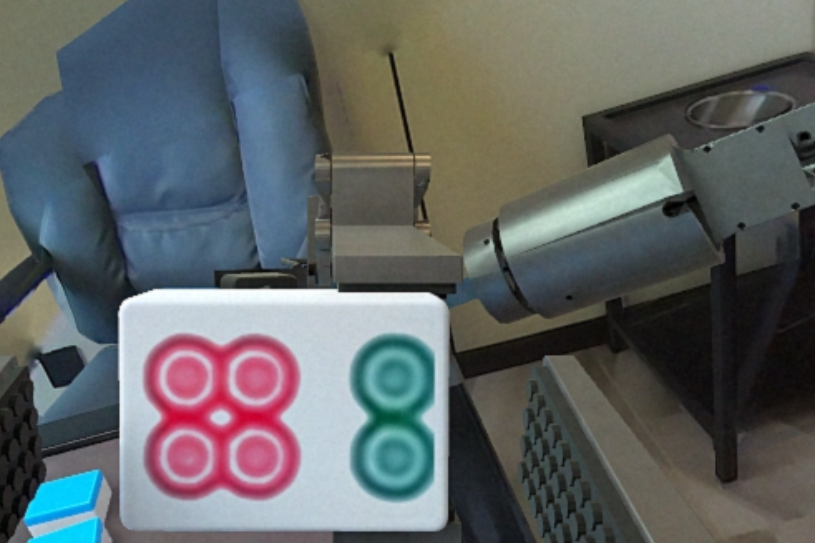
fingertip offset to point column 405, row 223 (centimetres; use signs: + is right and down and forward):
[2.8, -0.1, 8.7]
point column 543, row 196 left/right from fingers (centimetres; count right as positive):
12.3
axial distance tip to point column 766, row 213 (centimetres):
24.1
point column 766, row 213 L-R distance from jaws (centimetres; count right as positive):
21.7
end effector approach offset of point column 543, row 196 (centimetres):
28.7
